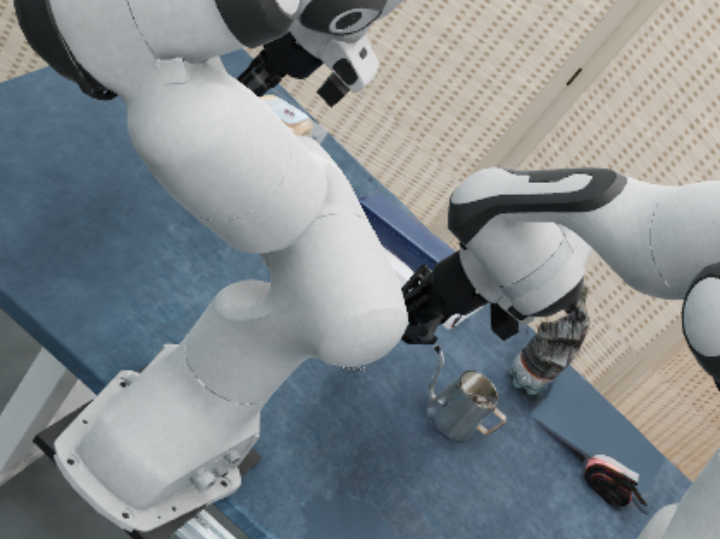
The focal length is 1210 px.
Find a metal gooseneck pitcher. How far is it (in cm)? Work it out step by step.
Location: (464, 405)
Opposite edges: (437, 431), (477, 372)
Apparent size = sqrt((477 - 437)^2 + (431 - 372)^2) = 71 px
Real size ≈ 10.0 cm
Depth = focal length * real size / apparent size = 1210 * 10.0 / 71 = 170.4 cm
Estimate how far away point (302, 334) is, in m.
1.157
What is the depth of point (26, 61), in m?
2.295
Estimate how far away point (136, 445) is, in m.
1.261
